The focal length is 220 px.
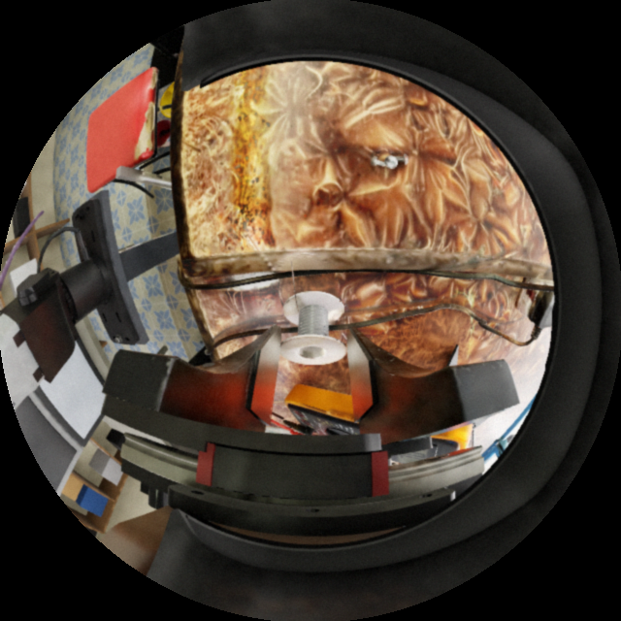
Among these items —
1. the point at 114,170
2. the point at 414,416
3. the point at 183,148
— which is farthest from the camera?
the point at 114,170

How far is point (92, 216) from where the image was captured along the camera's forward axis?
0.139 m

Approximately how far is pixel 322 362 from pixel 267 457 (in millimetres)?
143

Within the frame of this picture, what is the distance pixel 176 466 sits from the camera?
0.028 metres

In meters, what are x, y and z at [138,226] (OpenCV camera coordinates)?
(-1.200, -0.585, 1.084)

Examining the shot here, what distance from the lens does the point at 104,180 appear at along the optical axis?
37.6cm

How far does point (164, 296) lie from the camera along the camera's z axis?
1329 mm

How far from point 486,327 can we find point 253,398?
0.778 ft

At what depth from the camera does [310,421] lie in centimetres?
21.2

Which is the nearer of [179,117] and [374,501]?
[374,501]

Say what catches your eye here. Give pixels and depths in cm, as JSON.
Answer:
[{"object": "seat", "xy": [135, 143], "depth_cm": 33.3}, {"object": "white solder spool", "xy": [326, 310], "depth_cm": 16.9}]

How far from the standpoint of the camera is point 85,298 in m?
0.143

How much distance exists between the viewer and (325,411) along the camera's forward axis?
0.184m

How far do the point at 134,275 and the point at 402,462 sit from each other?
403 mm

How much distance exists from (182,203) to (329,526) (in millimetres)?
194

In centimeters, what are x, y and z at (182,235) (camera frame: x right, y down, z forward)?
(-10.4, -6.1, 14.7)

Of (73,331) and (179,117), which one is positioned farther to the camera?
(73,331)

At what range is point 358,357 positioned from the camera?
11.1 cm
